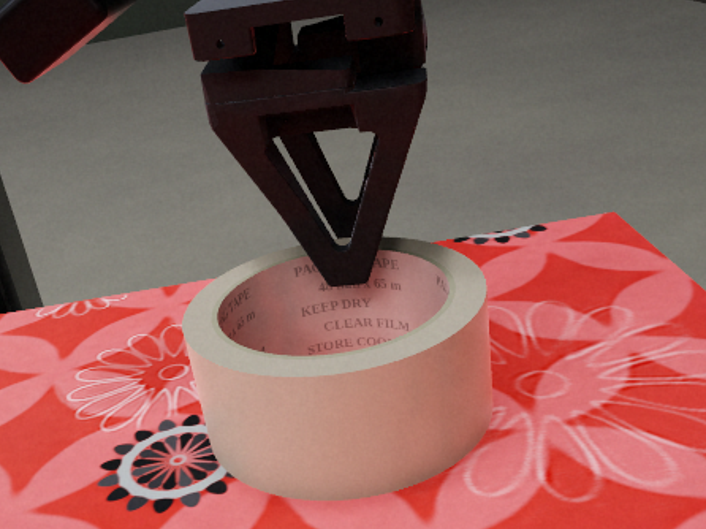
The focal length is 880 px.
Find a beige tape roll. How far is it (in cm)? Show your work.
Pixel: (301, 407)
Endpoints: (196, 387), (490, 354)
Size in pixels = √((490 - 196)² + (387 - 354)²) = 296 px
Actual size ≈ 9.3 cm
Distance = focal length × actual size / size in pixels = 880 × 9.3 / 296 = 27.6 cm
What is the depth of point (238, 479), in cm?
28.9
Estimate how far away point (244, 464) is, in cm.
28.2
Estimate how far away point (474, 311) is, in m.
0.270
